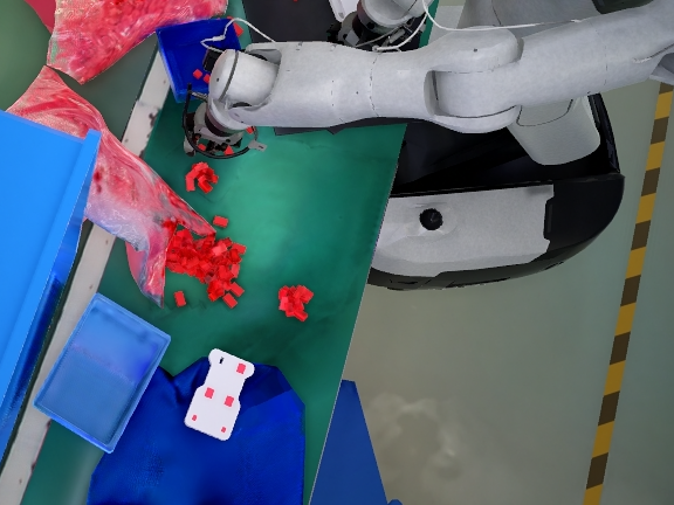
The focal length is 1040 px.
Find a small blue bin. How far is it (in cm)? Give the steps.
Location: (125, 365)
Endpoints: (70, 430), (136, 315)
Span in the image = √((136 − 70)² + (430 − 315)²) = 133 px
Actual span ≈ 18.9 cm
Distance from the camera = focal length × actual span ÷ span in the image = 1040 × 18.9 ÷ 133 = 147.8 cm
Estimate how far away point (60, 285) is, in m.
1.559
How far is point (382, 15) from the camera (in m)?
1.549
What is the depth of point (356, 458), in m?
1.901
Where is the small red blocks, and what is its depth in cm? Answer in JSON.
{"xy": [221, 276], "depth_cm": 159.3}
